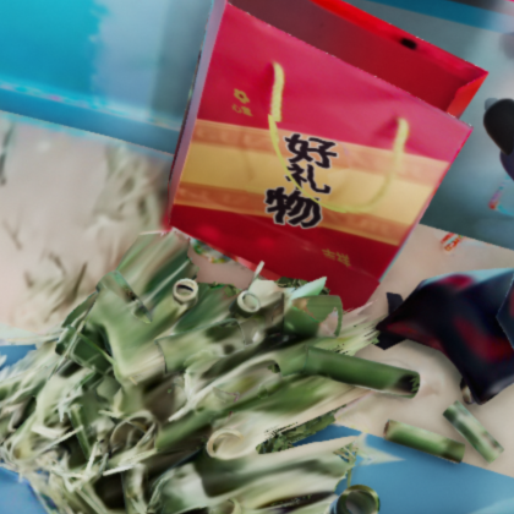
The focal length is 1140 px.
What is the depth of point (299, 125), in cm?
84.3
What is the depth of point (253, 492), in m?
0.878
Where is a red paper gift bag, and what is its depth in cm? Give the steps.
Pixel: (313, 196)
Opposite edges: (190, 84), (430, 200)
Size in pixels = sqrt((430 - 190)^2 + (200 - 84)^2) = 267 px
Physical size: about 21.0 cm
Distance from the camera = focal length * physical size / size in pixels = 1140 * 21.0 / 267 = 89.7 cm
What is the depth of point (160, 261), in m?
0.976
